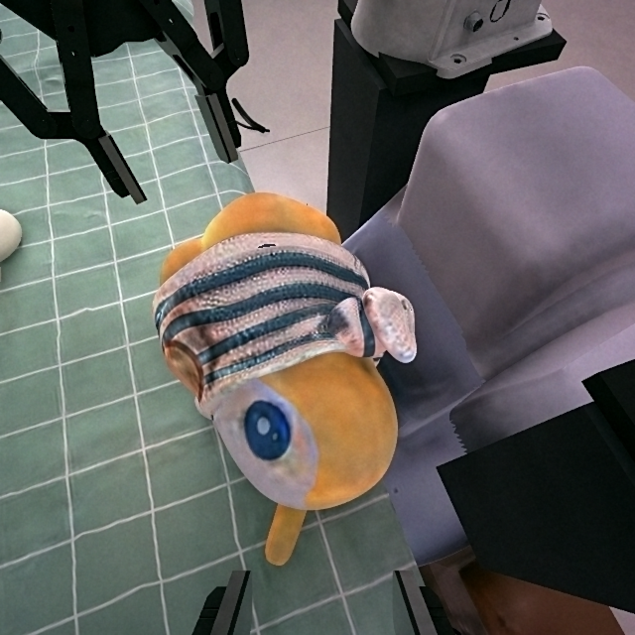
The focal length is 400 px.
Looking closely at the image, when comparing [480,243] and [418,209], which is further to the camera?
[418,209]

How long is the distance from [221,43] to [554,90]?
32.5 centimetres

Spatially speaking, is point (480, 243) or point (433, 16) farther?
point (433, 16)

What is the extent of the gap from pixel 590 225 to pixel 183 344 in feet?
1.022

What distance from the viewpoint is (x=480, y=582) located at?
26.42 inches

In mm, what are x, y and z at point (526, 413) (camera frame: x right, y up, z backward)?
(343, -157, -662)

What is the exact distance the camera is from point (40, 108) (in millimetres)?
187

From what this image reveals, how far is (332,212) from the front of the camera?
2.475ft

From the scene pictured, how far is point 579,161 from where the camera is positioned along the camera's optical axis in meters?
0.342

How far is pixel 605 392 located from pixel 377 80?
0.373 m

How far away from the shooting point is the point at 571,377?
68.6 centimetres

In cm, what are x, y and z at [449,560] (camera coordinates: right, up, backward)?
(25.2, -46.1, -76.6)

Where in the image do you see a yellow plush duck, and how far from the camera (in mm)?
[280, 321], 187 mm

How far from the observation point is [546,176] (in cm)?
33.4

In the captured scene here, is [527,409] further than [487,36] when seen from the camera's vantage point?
Yes

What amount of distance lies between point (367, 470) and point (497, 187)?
0.870 feet

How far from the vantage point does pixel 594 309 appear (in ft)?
1.264

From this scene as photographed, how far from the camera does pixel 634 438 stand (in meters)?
0.258
